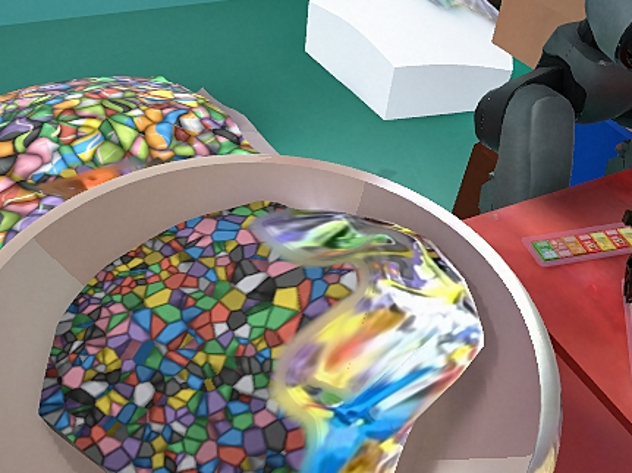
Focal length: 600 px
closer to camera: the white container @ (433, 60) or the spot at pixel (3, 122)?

The spot at pixel (3, 122)

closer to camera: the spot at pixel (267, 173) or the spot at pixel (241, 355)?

The spot at pixel (241, 355)

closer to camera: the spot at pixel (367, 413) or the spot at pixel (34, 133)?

The spot at pixel (367, 413)

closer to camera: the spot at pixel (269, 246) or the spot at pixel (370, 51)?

The spot at pixel (269, 246)

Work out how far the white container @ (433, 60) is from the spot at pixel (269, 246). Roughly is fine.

Approx. 156 centimetres

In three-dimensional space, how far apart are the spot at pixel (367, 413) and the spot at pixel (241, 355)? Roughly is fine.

Approx. 10 centimetres

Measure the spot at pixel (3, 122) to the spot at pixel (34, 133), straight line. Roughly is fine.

Approx. 8 centimetres

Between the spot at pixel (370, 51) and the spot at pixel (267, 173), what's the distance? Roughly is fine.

Approx. 152 centimetres

